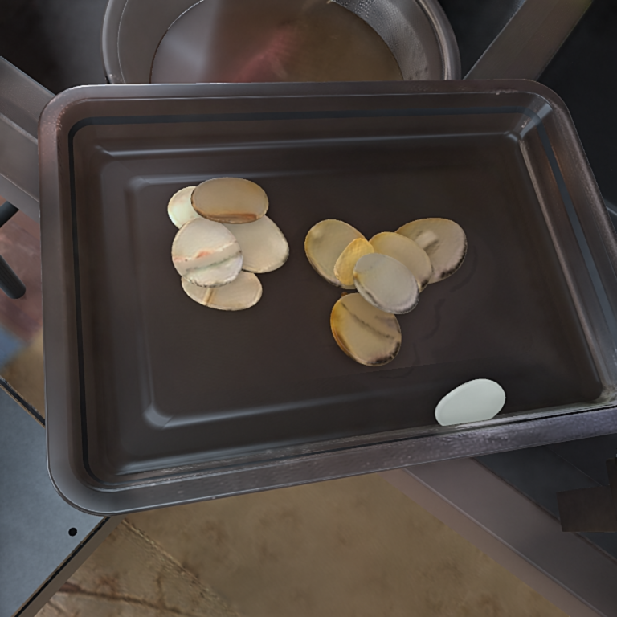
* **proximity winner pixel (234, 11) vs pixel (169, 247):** pixel (169, 247)
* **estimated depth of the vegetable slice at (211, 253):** 0.37 meters
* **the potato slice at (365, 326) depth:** 0.37 meters
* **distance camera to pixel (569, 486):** 0.38 meters
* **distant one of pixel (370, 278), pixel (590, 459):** pixel (590, 459)
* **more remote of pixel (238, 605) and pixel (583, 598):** pixel (238, 605)
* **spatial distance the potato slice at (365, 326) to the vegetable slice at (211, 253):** 0.10 meters
